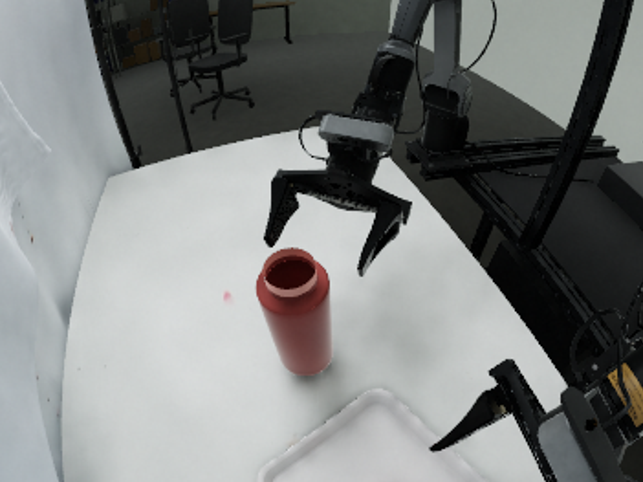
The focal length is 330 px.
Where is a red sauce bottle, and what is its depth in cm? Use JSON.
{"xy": [299, 283], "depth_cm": 35.6}
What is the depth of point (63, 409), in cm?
29.5
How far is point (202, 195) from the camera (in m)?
0.627
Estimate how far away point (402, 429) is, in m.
0.334
